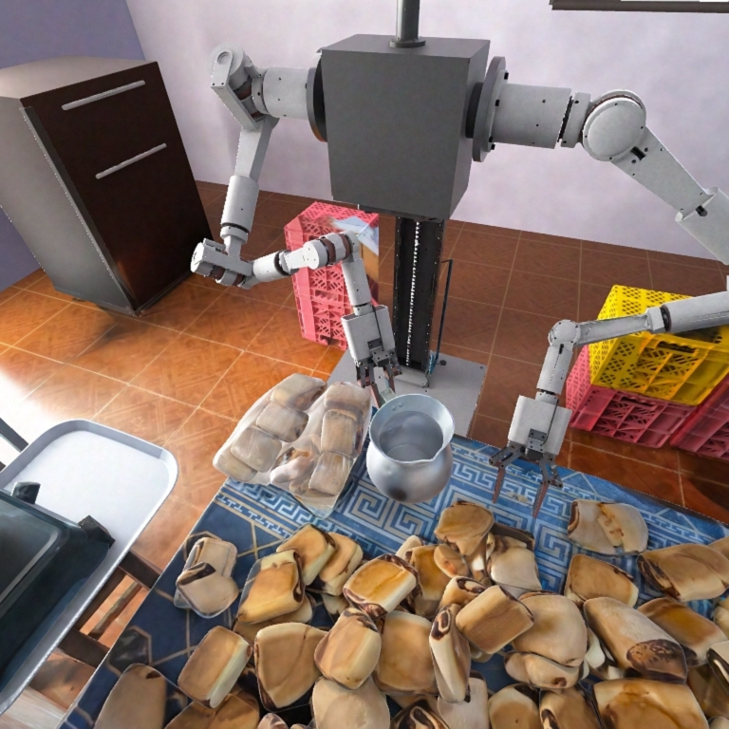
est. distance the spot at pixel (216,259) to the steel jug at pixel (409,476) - 23.4 in.
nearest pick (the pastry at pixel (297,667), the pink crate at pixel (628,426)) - The pastry.
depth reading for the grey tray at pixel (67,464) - 36.3 in.
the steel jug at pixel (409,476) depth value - 29.0 in.
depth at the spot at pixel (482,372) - 63.7 in.
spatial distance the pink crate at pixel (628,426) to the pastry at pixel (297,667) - 65.5 in.
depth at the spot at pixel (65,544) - 27.4 in.
